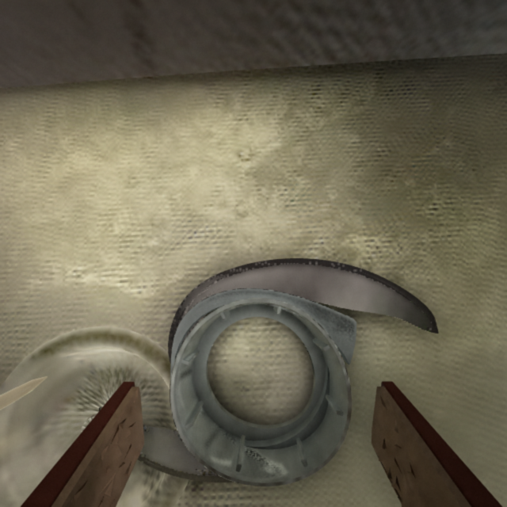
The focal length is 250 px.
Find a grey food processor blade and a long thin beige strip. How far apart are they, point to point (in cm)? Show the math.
Grey food processor blade: pixel (226, 447), depth ≈ 9.5 cm
Long thin beige strip: pixel (12, 398), depth ≈ 9.7 cm
Offset across the image ≈ 8.5 cm
Depth offset = 9.7 − 9.5 = 0.2 cm
Straight-line distance = √(offset across the image² + depth offset²) = √(8.5² + 0.2²) = 8.5 cm
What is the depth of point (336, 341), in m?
0.093
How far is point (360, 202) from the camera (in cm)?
12.6
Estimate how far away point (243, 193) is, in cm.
12.6
